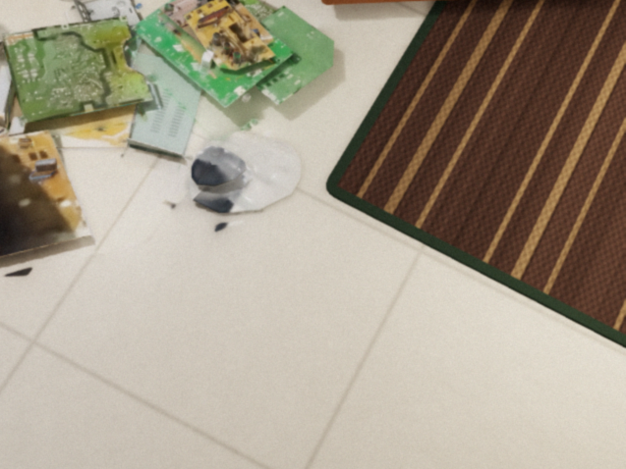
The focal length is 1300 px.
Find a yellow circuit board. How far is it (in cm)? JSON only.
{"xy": [207, 20], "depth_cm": 227.9}
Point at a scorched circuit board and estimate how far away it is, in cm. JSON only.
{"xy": [28, 211], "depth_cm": 212.7}
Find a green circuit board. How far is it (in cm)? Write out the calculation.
Position in the image: (58, 60)
Edge pixels: (12, 79), (124, 57)
Size in the image = √((124 − 12)² + (79 − 57)²) = 114 px
Real size ≈ 20.0 cm
Depth = focal length × real size ÷ size in the image = 1300 × 20.0 ÷ 114 = 228.1 cm
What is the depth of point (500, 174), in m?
2.289
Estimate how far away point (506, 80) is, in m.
2.392
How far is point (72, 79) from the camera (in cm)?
225.1
